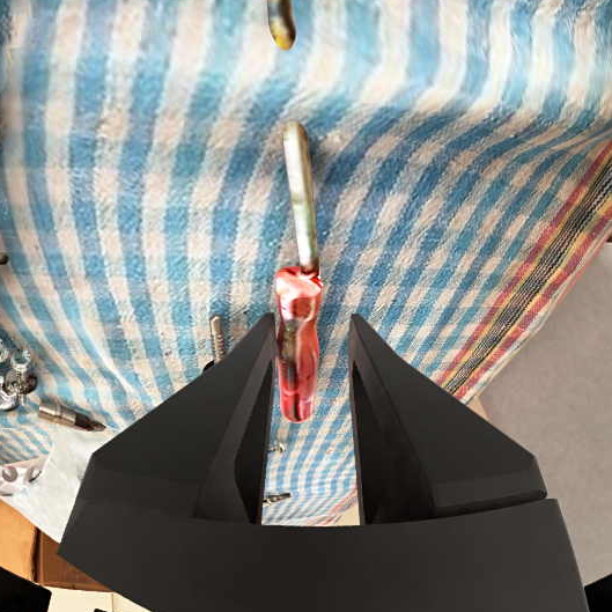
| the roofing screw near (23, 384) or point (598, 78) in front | point (598, 78) |
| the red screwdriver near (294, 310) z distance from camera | 100 millimetres |
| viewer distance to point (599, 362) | 194 millimetres |
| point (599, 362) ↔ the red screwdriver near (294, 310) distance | 221 millimetres |
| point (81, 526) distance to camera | 38 millimetres |
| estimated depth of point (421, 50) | 61 millimetres |
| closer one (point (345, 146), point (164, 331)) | point (345, 146) |
